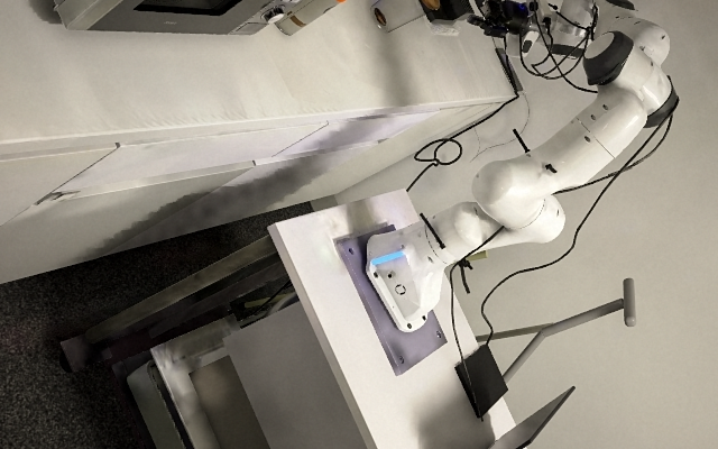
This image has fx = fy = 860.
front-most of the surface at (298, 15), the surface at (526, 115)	the surface at (298, 15)
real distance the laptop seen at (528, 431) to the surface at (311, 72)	0.8 m
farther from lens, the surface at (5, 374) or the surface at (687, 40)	the surface at (687, 40)
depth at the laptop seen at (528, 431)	1.7 m
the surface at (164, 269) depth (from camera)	2.4 m
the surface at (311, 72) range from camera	1.6 m
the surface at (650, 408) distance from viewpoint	2.7 m
